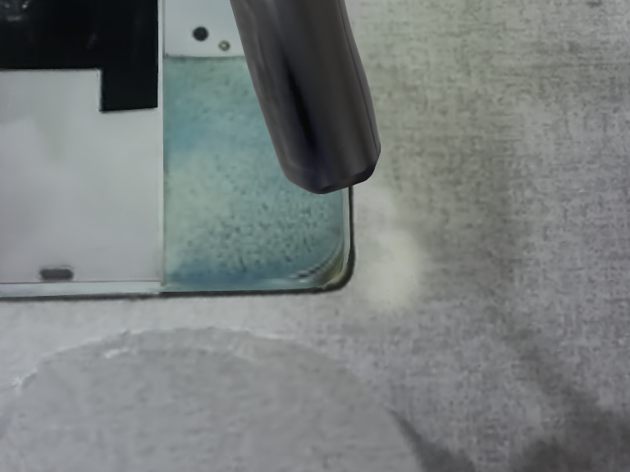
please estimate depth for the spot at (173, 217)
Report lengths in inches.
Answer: 23.4 inches.
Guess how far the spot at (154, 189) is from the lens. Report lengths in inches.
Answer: 23.6 inches.
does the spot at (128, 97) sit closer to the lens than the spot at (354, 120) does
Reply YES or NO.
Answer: NO.
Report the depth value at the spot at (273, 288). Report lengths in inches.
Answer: 23.4 inches.
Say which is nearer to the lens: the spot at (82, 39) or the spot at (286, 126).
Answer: The spot at (286, 126).
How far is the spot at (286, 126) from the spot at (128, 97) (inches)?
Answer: 7.6 inches.
